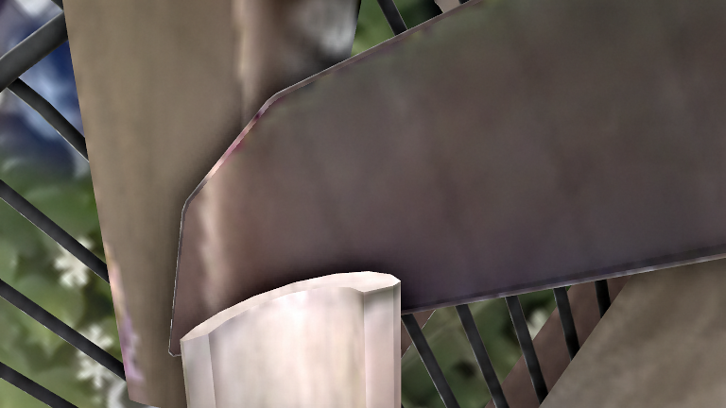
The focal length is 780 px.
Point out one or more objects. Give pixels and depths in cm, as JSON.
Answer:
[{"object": "round wire basket", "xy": [29, 57], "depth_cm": 8.0}]

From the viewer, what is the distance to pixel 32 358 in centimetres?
37.8

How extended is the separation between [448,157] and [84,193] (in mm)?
315

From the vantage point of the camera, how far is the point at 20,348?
37.6cm

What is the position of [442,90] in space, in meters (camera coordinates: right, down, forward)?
(0.008, -0.011, 0.076)

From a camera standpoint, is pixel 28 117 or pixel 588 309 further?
pixel 28 117

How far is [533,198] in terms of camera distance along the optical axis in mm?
76

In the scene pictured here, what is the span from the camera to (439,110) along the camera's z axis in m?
0.08

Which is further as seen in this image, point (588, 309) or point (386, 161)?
point (588, 309)

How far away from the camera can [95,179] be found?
81 millimetres

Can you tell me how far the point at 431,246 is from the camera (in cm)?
7.8

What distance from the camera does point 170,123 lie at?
79 mm

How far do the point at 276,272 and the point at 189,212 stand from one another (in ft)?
0.04

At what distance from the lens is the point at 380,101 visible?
0.250 feet

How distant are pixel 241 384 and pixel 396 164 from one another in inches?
1.02

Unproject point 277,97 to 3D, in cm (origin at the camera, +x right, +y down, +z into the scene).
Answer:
(-0.8, -1.0, 7.7)

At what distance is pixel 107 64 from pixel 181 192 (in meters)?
0.01
